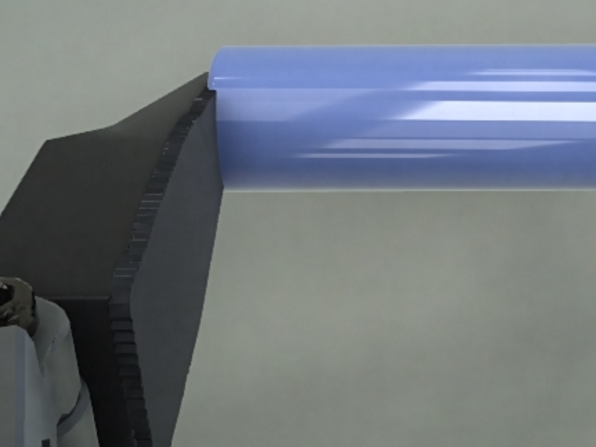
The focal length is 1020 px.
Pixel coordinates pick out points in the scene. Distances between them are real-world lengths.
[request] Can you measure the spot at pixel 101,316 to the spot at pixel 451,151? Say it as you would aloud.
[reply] five centimetres
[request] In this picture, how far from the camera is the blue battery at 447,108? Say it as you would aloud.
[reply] twelve centimetres
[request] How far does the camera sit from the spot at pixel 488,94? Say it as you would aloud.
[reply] twelve centimetres
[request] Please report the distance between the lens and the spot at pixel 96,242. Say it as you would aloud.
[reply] eight centimetres
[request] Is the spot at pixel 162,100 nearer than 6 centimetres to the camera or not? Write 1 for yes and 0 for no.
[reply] 0
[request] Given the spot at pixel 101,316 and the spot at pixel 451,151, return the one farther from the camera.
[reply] the spot at pixel 451,151
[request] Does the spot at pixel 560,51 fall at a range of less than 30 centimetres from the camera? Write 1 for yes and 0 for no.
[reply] 1
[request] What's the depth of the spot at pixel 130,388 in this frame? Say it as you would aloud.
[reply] eight centimetres
